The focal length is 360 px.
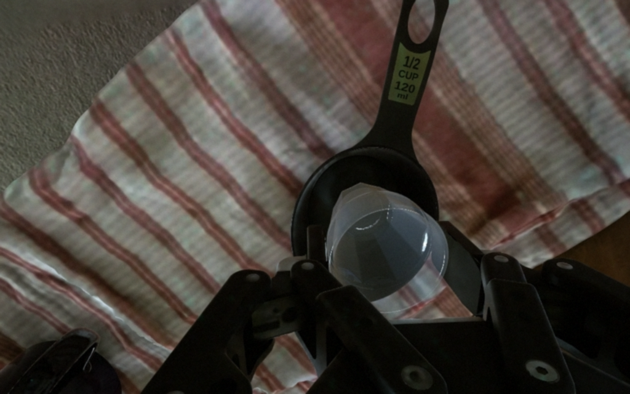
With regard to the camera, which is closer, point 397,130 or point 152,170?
point 397,130

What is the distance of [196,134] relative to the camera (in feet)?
0.69

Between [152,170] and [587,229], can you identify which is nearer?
[152,170]

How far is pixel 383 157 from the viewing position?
209mm

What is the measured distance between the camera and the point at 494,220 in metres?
0.23

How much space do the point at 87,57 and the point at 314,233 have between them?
3.448 feet

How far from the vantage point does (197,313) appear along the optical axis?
0.24 metres

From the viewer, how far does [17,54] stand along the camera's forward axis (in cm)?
92.2

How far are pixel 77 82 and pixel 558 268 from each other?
3.760ft

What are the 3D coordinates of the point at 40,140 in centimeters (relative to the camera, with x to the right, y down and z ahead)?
(-76.5, -15.7, 99.2)

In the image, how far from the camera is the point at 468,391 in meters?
0.07

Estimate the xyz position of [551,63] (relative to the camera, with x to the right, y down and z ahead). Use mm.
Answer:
(139, -79, 209)

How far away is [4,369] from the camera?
228mm

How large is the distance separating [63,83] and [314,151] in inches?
40.46

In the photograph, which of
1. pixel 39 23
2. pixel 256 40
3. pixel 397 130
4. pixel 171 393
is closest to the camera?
pixel 171 393

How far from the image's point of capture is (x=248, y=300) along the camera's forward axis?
10.5cm

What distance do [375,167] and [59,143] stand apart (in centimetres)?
108.9

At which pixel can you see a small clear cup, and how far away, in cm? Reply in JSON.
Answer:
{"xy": [378, 225], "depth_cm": 20.4}
